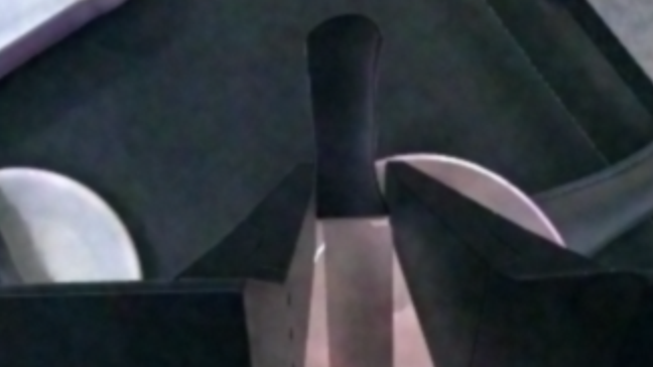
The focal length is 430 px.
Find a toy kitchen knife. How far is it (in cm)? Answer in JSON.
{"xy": [357, 291], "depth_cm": 10.1}
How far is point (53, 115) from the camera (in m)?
0.182
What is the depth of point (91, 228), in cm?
16.9
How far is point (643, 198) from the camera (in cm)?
15.7
